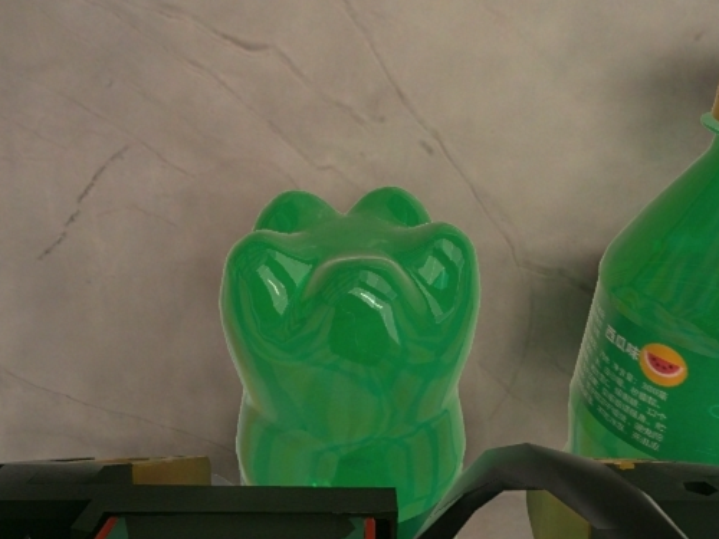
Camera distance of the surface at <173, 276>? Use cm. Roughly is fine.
Somewhere near 23 centimetres.
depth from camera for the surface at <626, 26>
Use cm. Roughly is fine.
It's about 19 centimetres away.
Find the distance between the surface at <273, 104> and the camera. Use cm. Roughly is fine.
About 20 centimetres from the camera.
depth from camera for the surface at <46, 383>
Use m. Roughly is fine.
0.24 metres from the camera.
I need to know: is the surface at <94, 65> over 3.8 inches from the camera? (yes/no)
Yes
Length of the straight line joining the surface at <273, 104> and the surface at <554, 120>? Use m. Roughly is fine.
Just about 0.07 metres.
